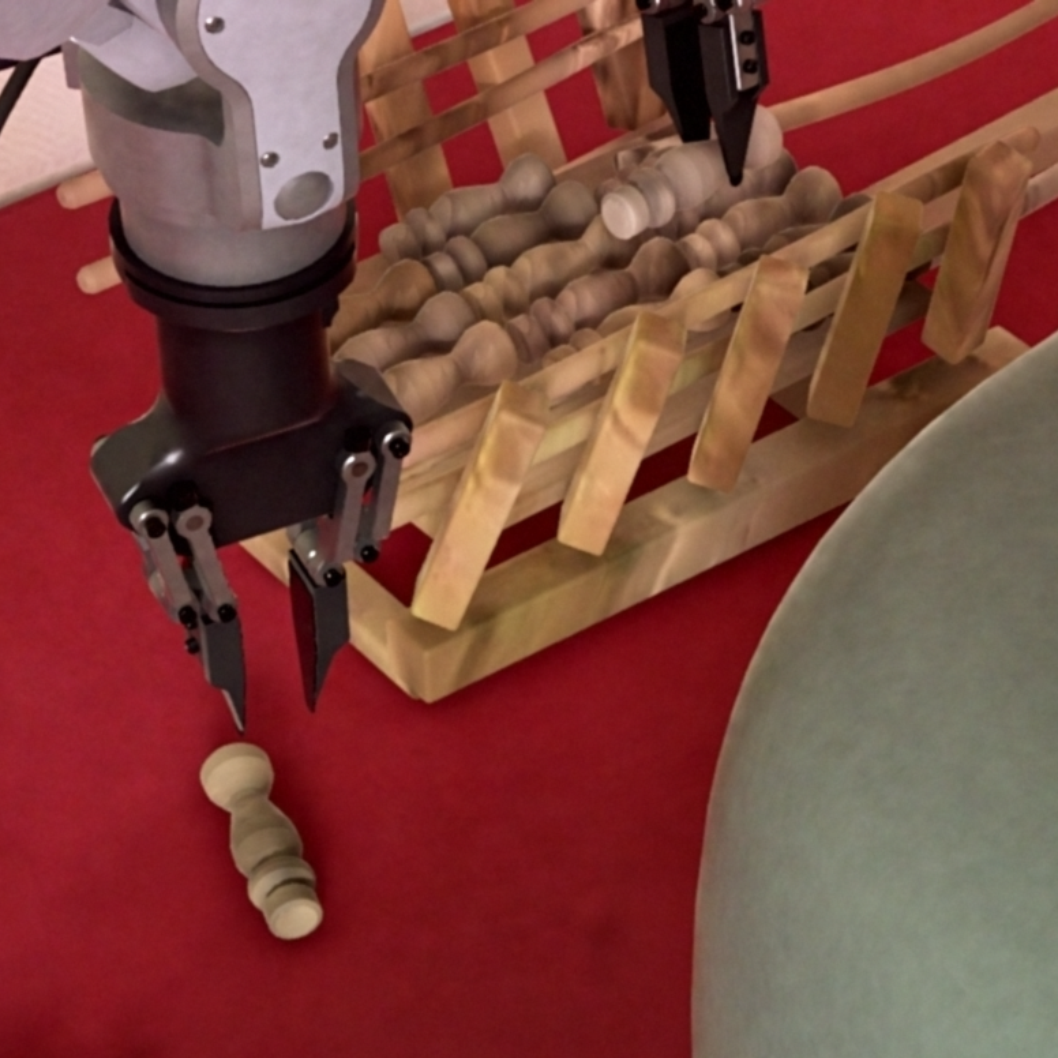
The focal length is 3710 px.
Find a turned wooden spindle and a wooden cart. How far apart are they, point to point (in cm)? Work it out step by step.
Turned wooden spindle: at (276, 837), depth ≈ 117.9 cm
Wooden cart: at (629, 558), depth ≈ 126.9 cm
Offset in the image plane ≈ 14.7 cm
Depth offset = 126.9 − 117.9 = 9.0 cm
Distance = √(offset in the image plane² + depth offset²) = √(14.7² + 9.0²) = 17.2 cm
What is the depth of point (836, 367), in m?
1.286
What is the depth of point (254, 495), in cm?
108.4
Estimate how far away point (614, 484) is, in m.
1.235
